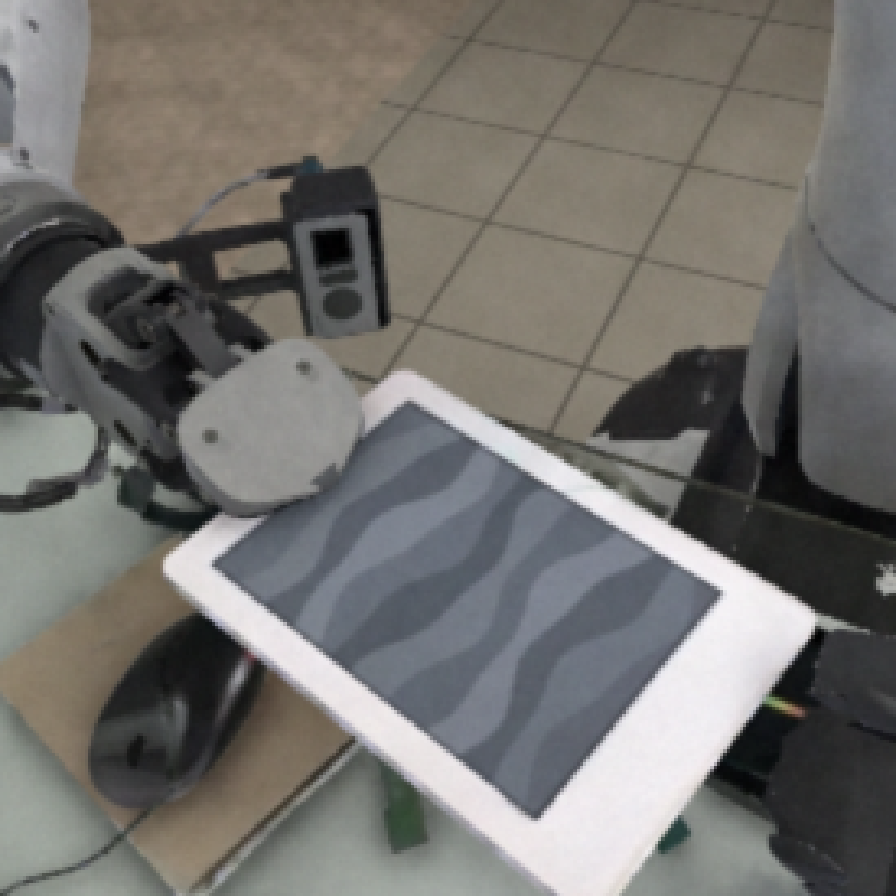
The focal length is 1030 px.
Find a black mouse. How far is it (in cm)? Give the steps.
Pixel: (158, 698)
Edge pixels: (120, 679), (220, 758)
Span in pixels = √((220 - 120)² + (758 - 679)²) = 127 px
Real span ≈ 5.8 cm
Depth = focal length · real span / span in pixels = 1030 · 5.8 / 127 = 47.0 cm
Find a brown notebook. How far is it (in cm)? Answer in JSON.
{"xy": [180, 829], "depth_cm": 44.5}
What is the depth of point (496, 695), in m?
0.281
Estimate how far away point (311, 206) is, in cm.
39.7
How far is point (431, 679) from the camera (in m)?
0.285
